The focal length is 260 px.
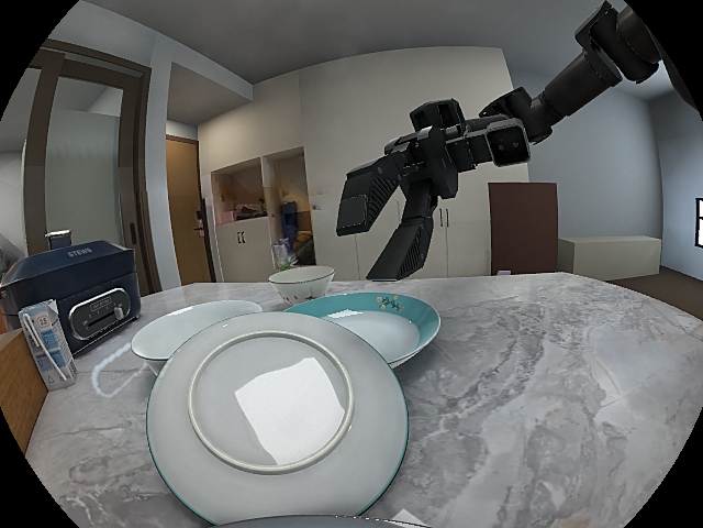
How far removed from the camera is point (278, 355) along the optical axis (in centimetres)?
17.6

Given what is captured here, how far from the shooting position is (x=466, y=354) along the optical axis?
247 mm

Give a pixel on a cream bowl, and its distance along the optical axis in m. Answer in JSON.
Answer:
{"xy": [312, 281], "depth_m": 0.380}

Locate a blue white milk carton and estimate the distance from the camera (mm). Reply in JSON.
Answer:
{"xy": [75, 369], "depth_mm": 195}

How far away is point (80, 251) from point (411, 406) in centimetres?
56.3

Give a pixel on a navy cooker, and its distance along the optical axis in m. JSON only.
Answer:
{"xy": [80, 277], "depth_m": 0.269}

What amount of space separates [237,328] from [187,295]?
0.532 meters

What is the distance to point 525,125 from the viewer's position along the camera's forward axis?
42.6 cm

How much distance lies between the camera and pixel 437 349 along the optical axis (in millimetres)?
268

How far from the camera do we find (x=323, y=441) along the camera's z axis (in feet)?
0.410

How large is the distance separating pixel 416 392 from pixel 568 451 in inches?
5.42

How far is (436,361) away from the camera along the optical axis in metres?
0.245

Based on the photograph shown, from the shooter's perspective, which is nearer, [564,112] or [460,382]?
[460,382]

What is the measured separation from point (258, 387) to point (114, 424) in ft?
0.595

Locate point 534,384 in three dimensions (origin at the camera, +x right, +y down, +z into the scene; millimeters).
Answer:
(161, 106, 174)

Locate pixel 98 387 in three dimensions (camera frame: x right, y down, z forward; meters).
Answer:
(-0.314, 0.153, 0.187)

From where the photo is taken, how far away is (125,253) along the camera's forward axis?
391 millimetres

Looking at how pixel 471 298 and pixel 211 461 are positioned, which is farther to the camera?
pixel 471 298

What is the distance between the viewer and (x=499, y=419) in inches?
5.89

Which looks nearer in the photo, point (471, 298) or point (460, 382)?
point (460, 382)

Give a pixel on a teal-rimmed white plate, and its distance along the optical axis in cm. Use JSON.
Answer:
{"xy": [219, 425], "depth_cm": 12.1}
